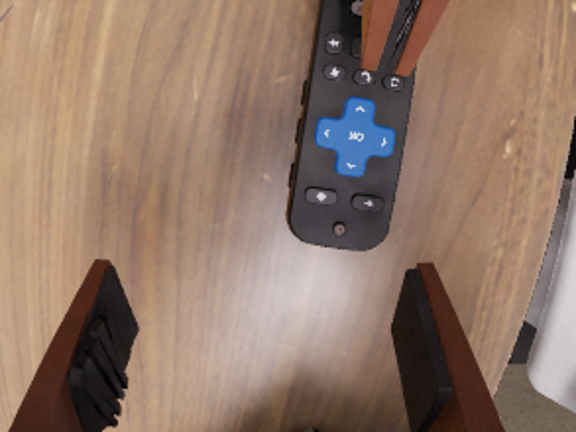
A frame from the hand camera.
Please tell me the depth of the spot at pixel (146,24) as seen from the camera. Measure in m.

0.165 m

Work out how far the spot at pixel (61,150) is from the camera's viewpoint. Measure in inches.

7.0 in

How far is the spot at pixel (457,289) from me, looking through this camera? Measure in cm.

19.0 cm

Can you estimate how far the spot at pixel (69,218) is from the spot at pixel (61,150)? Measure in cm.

3.2 cm

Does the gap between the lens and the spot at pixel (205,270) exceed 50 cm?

no

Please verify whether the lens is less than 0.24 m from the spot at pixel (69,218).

yes

